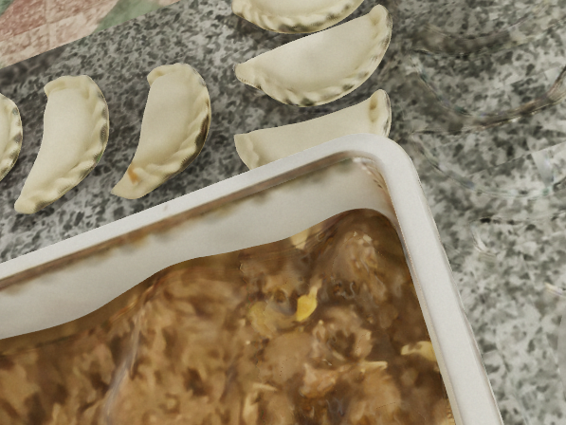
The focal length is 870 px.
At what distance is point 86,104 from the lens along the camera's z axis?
586 millimetres

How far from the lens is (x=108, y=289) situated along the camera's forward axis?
46.3cm

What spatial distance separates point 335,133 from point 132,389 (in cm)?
17.7

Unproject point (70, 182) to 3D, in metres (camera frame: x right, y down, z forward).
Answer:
(-0.134, -0.020, 0.571)

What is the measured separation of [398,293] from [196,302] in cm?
10.3

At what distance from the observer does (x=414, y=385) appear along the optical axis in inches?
14.98

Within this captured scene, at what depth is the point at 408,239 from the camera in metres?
0.378

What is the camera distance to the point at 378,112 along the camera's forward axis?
19.90 inches

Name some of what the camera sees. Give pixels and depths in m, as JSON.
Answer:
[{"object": "uncooked empanada", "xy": [298, 68], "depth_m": 0.535}]

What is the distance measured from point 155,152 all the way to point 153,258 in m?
0.120

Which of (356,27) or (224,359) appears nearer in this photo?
(224,359)

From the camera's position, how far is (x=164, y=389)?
1.440ft

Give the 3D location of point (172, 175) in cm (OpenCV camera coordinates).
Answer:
(-6.8, -2.3, 55.2)

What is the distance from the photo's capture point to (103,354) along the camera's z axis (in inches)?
18.37

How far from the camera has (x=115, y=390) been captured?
0.454 metres

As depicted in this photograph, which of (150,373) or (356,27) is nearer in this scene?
(150,373)

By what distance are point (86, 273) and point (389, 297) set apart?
15.1cm
